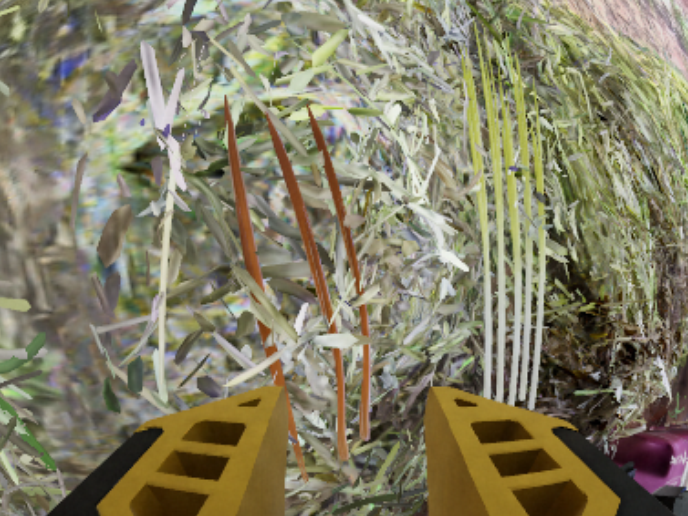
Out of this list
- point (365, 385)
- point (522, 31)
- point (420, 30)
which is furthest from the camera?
point (522, 31)

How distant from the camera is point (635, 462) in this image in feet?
1.854

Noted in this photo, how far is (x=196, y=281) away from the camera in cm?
18.3

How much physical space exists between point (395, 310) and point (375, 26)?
0.237m

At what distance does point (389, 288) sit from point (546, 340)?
35.5 centimetres

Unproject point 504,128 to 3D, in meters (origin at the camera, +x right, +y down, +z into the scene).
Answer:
(0.177, -0.146, 0.390)

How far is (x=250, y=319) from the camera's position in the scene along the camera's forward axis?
180 mm

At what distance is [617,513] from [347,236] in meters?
0.205

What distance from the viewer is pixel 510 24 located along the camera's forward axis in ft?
1.735

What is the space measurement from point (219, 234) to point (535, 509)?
186 millimetres

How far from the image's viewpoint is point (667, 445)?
53.2 centimetres

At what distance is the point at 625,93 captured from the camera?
550 mm

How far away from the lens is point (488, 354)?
419 millimetres

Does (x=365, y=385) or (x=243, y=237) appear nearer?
(x=243, y=237)

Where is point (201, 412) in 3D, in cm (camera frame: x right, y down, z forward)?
(-2.9, 3.1, 7.2)

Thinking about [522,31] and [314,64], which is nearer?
[314,64]

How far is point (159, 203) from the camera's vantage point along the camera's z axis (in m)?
0.185
